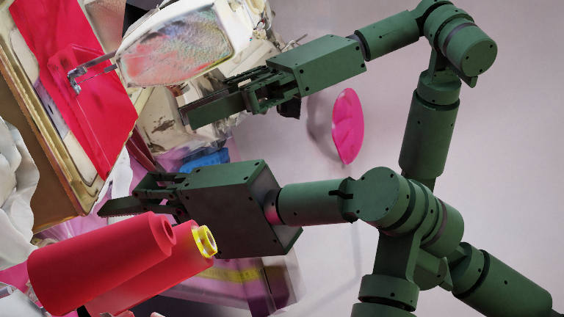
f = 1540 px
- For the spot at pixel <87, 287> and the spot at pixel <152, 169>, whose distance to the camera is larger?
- The spot at pixel <152, 169>.
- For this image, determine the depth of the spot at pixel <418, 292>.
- 4.7 ft.
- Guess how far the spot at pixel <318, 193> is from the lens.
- 4.8 ft.
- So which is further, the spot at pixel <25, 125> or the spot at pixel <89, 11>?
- The spot at pixel <89, 11>.
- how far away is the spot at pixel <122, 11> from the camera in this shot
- 5.8 ft.
